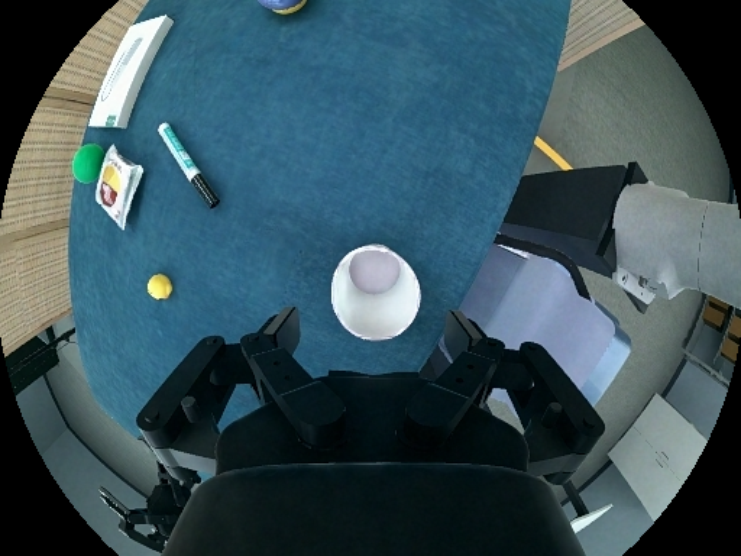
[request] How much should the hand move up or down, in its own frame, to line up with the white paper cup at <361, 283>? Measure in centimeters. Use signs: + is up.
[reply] -1.1
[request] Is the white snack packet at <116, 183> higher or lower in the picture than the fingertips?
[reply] higher
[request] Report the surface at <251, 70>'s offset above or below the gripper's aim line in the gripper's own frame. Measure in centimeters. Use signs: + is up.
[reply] 24.0
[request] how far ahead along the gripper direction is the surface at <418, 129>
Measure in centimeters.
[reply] 12.1
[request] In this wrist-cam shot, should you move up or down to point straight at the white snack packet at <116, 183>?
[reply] up
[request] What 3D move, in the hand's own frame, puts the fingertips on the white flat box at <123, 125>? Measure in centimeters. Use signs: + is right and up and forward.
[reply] (-36.3, 22.7, 11.3)
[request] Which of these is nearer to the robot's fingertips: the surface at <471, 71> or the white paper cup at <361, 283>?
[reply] white paper cup at <361, 283>
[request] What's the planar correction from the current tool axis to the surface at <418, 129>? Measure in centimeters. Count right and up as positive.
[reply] (4.7, 15.0)
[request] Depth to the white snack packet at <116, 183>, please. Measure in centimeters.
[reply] 21.1
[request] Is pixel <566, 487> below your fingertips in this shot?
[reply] yes
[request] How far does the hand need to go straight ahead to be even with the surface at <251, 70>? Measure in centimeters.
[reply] 12.0
